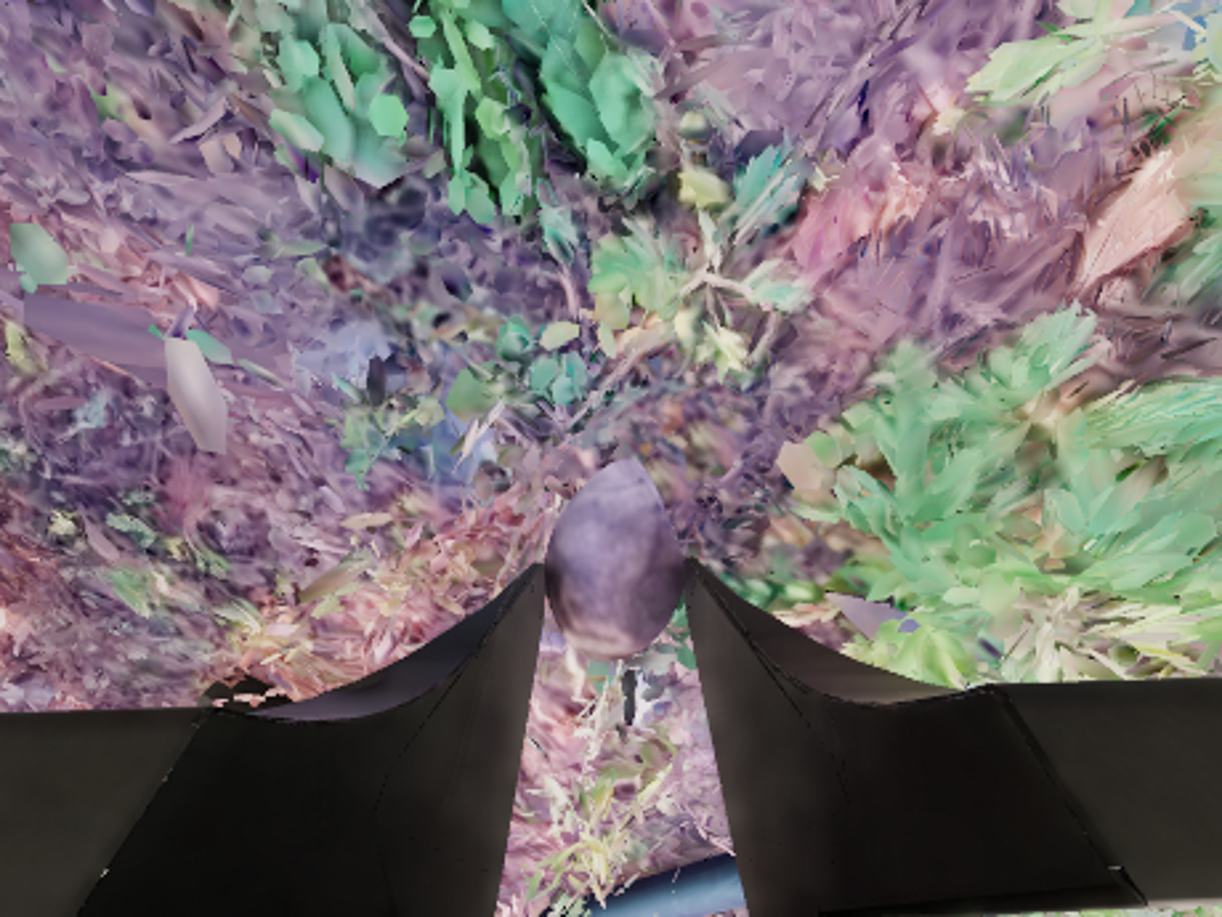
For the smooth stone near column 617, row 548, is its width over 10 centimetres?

nope

